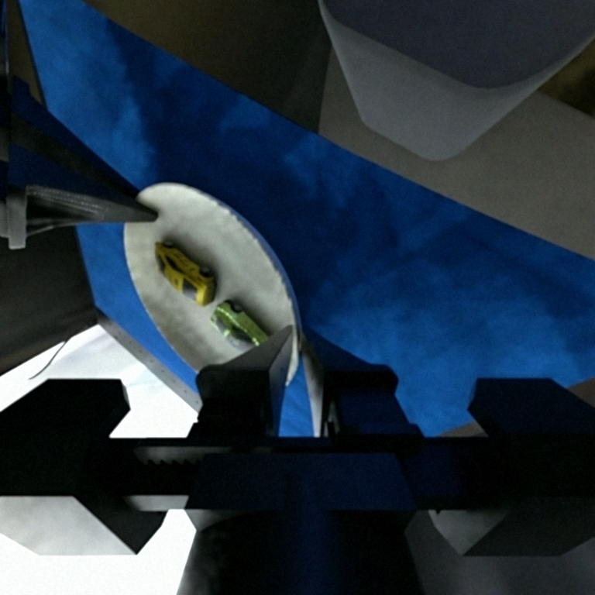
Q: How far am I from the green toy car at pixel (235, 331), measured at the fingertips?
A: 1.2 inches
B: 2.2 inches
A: B
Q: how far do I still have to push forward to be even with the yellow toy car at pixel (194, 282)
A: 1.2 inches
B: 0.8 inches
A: A
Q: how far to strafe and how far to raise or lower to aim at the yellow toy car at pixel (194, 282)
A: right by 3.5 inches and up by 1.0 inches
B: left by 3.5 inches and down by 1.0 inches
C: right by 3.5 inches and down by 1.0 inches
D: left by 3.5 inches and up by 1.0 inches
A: D
